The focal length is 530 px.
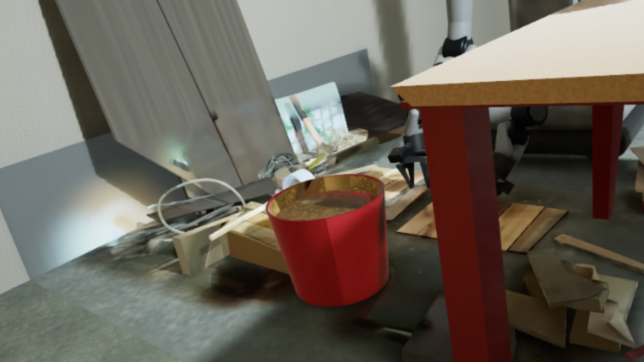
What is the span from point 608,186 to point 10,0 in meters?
1.443

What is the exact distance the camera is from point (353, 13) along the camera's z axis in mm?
2289

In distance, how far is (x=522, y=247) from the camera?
1.045m

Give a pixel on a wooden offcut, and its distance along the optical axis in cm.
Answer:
(560,291), 78.4 cm

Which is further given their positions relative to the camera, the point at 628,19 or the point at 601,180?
the point at 601,180

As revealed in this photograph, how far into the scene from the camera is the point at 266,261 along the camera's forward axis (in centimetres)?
117.7

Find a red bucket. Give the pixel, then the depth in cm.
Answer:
[326,210], 103.0 cm

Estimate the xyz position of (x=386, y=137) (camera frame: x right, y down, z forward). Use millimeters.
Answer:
(247, -165, 2015)

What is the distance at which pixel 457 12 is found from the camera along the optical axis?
149.9 cm

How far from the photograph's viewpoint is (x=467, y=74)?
0.441 metres

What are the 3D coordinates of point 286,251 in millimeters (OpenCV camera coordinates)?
(-67, 130, 980)

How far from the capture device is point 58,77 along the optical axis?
140.1 centimetres

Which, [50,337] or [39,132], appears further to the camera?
[39,132]

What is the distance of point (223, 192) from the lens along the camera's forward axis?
1.523 m

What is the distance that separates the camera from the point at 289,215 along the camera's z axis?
40.69 inches

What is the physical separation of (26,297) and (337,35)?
59.67 inches

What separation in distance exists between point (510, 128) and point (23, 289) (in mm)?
1259

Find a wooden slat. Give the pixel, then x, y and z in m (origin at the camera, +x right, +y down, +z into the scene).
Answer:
(415, 193), at (0.243, 0.033, 1.374)

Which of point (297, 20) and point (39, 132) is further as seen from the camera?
point (297, 20)

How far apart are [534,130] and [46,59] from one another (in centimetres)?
130.7
